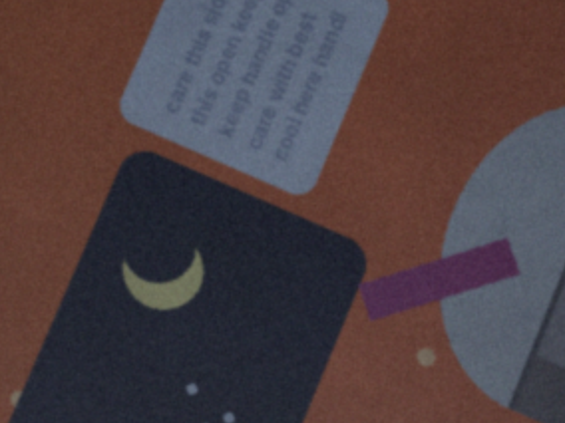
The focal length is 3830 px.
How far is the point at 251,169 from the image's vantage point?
58.2 centimetres

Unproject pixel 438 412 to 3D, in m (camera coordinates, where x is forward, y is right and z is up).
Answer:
(0.575, 0.023, -0.030)

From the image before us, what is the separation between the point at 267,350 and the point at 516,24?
64 millimetres

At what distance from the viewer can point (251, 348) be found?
575mm

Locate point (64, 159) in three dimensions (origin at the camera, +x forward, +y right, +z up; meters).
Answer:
(0.579, -0.033, 0.008)

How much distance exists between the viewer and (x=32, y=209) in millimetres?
577

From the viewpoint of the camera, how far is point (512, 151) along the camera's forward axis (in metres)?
0.586

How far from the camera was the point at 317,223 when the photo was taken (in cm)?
58.1

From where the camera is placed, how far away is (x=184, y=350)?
1.884 feet

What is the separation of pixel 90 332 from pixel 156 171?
27 mm

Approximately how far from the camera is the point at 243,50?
1.922 feet

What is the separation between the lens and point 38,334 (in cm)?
57.3

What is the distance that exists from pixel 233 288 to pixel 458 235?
0.035 m

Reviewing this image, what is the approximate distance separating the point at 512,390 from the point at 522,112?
0.143 ft

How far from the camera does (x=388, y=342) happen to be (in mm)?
577

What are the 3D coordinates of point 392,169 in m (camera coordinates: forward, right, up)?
(0.583, 0.017, 0.006)
